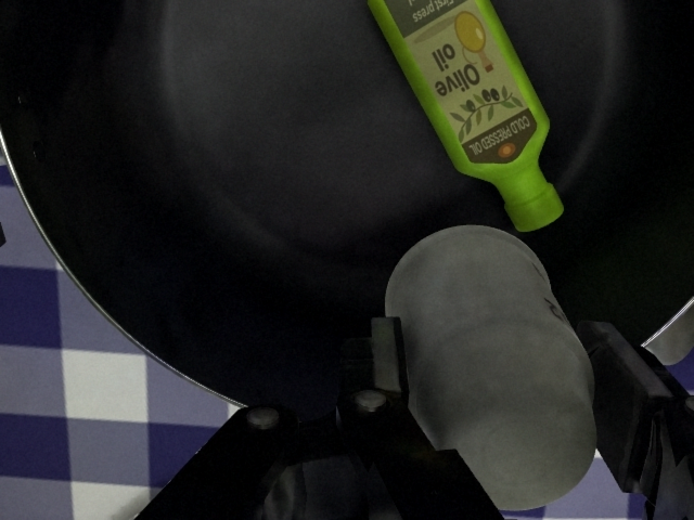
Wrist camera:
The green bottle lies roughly 6 inches from the fingertips.
